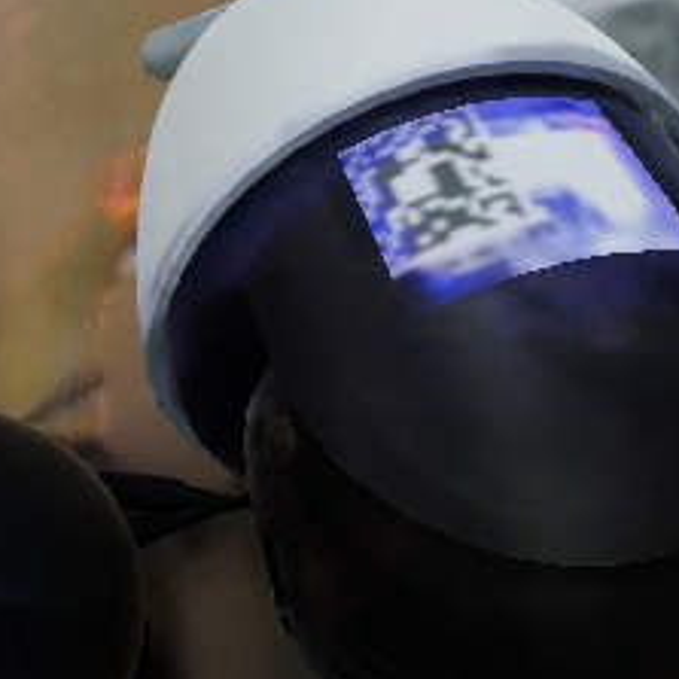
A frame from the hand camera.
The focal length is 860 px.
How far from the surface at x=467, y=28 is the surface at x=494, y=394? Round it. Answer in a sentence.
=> It comes to 0.06 m.
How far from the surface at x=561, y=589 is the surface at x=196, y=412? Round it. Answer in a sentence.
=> It comes to 0.07 m.
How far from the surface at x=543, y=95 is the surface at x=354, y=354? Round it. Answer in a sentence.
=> It comes to 0.05 m.
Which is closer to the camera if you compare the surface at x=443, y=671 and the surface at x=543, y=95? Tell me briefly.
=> The surface at x=443, y=671, I think.
